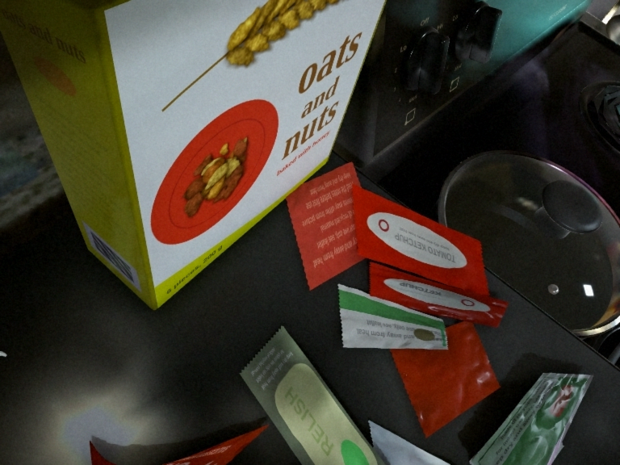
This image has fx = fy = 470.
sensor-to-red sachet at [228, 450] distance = 7 inches
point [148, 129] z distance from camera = 5 inches
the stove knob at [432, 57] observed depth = 14 inches
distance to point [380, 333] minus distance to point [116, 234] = 2 inches
